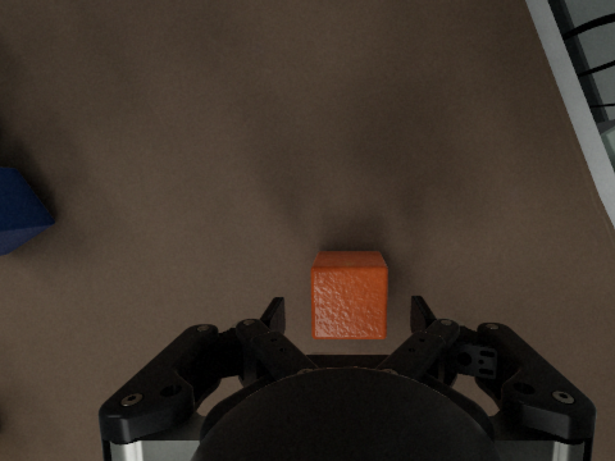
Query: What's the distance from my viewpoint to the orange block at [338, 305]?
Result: 20.5 centimetres.
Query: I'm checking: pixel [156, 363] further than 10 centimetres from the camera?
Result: Yes.
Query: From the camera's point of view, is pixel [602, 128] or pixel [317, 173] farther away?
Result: Pixel [602, 128].
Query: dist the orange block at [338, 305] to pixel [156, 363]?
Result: 11.1 centimetres.
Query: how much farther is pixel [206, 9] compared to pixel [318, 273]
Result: 3.4 centimetres.
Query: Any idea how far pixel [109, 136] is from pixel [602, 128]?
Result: 62.0 centimetres.
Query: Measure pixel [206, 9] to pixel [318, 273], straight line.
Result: 19.9 centimetres.
